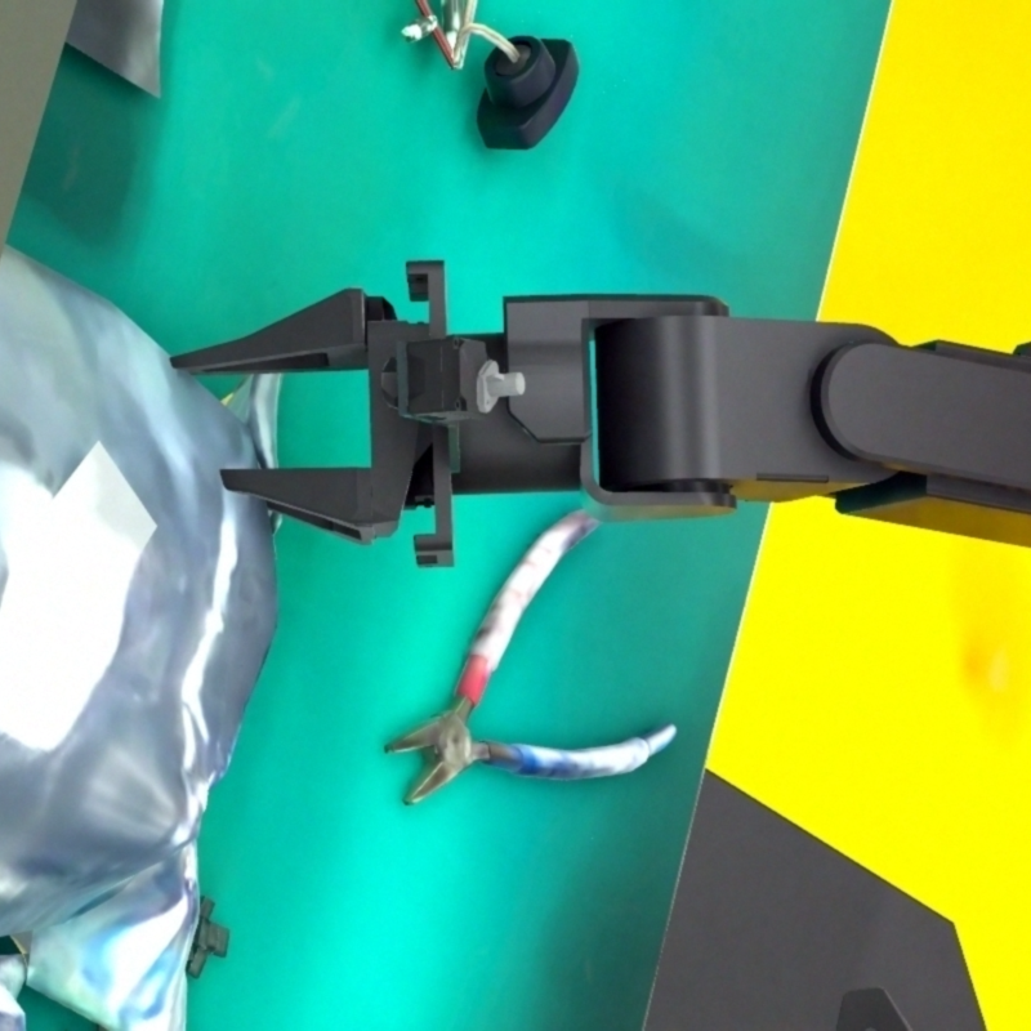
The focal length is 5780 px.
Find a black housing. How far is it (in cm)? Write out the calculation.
Location: (520, 99)
Edges: (519, 149), (536, 36)
Apparent size = sqrt((536 - 519)^2 + (149 - 36)^2) = 114 px
True size: about 4.4 cm
Depth = focal length * true size / apparent size = 5780 * 4.4 / 114 = 223.1 cm
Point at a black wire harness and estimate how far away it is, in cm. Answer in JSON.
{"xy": [452, 21], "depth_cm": 217.5}
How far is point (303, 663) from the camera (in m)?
2.112
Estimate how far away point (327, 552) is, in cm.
212.6
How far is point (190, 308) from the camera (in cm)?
208.8
